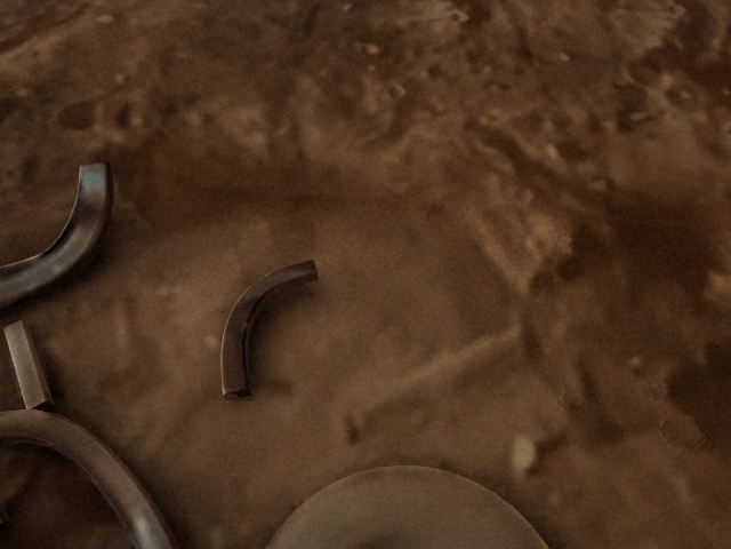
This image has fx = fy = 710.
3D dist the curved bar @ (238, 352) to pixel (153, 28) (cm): 21.2
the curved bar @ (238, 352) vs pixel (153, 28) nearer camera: curved bar @ (238, 352)
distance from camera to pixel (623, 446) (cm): 24.3
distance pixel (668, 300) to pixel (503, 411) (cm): 9.3
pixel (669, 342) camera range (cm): 27.8
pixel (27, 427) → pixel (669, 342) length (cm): 23.7
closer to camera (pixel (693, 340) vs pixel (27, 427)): pixel (27, 427)
